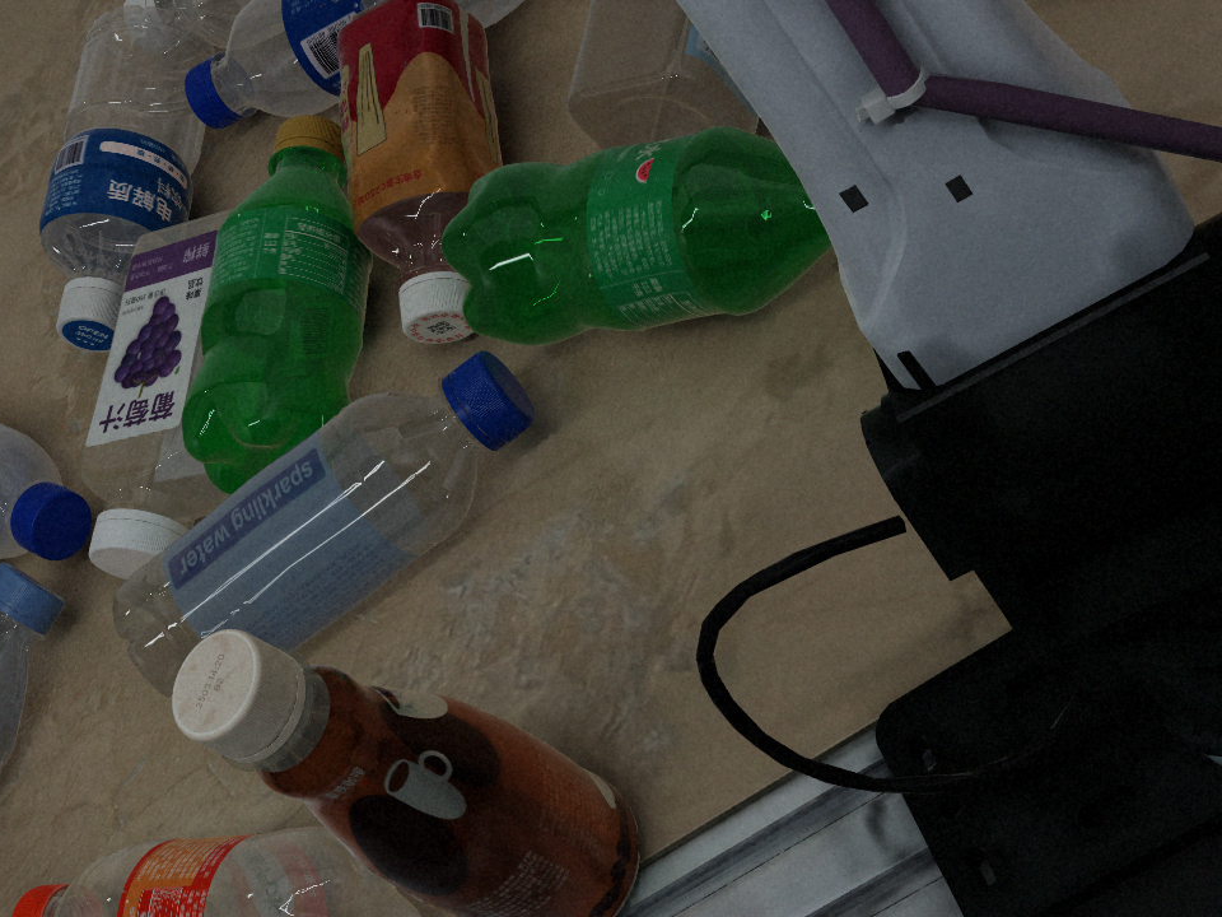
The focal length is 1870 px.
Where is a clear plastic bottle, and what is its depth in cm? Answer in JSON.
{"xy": [388, 459], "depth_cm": 63.1}
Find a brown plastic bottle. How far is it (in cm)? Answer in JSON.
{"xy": [535, 822], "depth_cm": 52.3}
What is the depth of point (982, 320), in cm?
36.3
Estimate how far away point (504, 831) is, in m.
0.515
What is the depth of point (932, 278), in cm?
35.8
